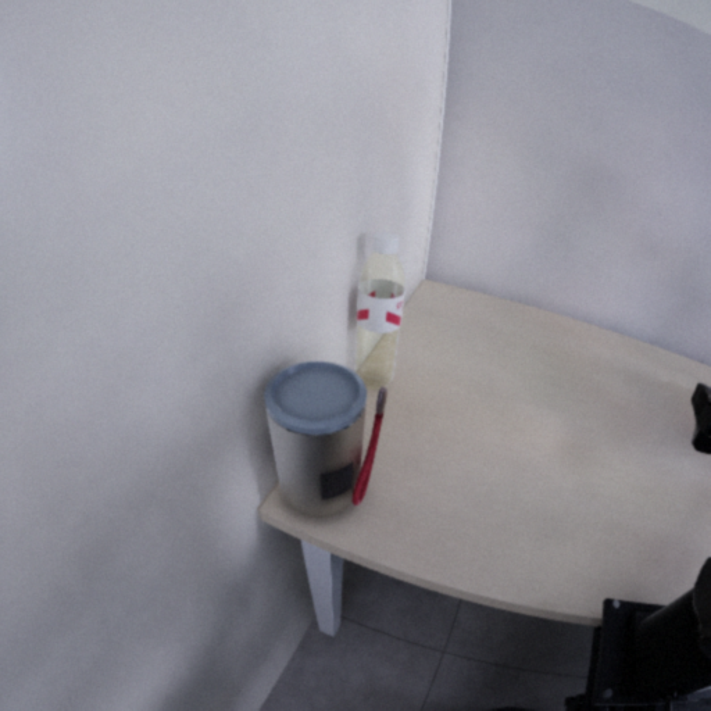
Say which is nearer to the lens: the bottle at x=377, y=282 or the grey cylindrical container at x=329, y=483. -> The grey cylindrical container.
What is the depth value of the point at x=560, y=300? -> 30.0 inches.
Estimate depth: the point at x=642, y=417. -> 19.2 inches.
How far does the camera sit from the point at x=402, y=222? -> 23.3 inches.
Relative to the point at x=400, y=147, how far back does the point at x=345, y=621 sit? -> 14.2 inches.
